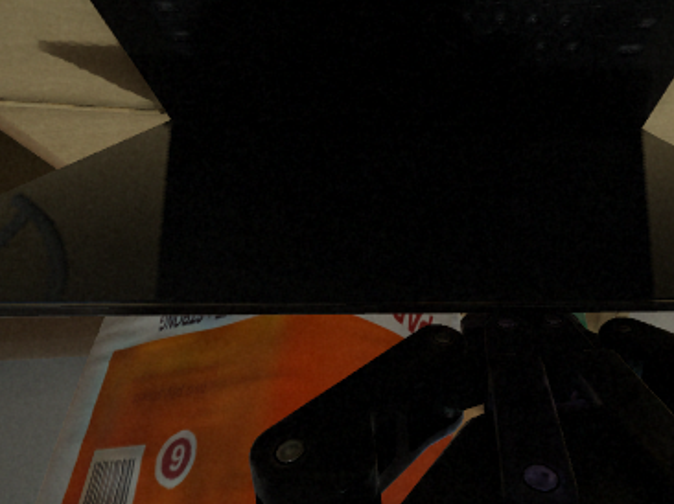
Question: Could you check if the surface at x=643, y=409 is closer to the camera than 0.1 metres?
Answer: Yes.

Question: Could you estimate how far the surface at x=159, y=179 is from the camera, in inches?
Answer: 9.2 inches.

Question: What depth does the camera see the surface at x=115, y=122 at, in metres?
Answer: 0.388 metres.

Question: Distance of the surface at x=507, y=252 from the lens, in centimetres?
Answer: 14.4 centimetres.

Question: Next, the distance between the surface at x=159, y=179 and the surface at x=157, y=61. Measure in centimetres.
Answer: 11.0 centimetres.

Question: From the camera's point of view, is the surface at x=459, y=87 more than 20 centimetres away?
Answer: Yes.

